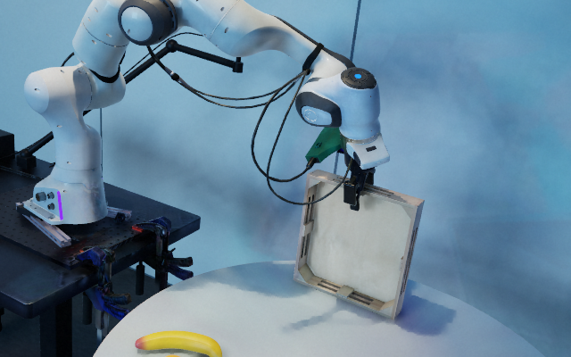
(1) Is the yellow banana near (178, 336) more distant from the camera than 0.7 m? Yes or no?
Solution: Yes.
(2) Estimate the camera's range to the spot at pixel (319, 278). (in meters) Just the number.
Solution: 1.45
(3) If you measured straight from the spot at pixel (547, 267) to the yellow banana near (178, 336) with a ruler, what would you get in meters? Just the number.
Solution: 1.33
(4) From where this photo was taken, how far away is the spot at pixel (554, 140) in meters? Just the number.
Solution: 1.75
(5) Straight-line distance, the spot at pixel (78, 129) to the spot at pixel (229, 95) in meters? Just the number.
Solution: 1.02
